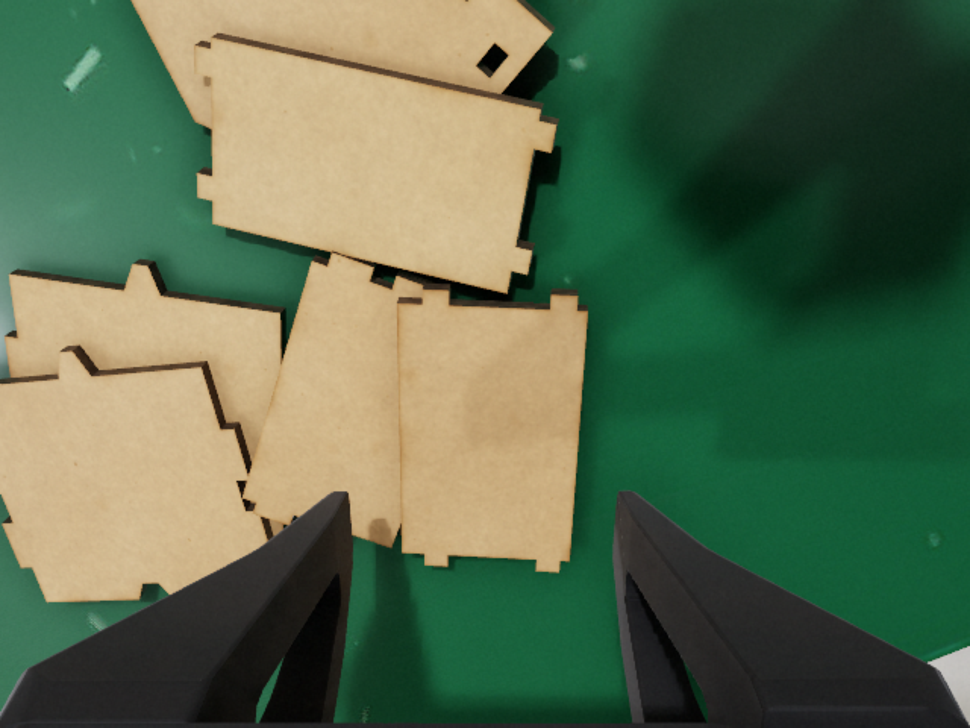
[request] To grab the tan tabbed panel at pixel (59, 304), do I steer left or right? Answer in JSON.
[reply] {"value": "left"}
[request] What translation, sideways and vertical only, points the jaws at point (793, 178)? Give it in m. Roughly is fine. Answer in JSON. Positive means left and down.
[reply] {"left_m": -0.05, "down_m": -0.06}
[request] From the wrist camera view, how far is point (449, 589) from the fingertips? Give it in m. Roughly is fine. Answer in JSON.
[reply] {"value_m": 0.04}
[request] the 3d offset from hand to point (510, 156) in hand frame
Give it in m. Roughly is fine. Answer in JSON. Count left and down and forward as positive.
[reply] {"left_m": 0.00, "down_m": -0.06, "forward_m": 0.02}
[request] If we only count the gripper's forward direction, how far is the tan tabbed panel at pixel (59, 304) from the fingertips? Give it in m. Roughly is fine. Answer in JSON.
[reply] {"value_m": 0.03}
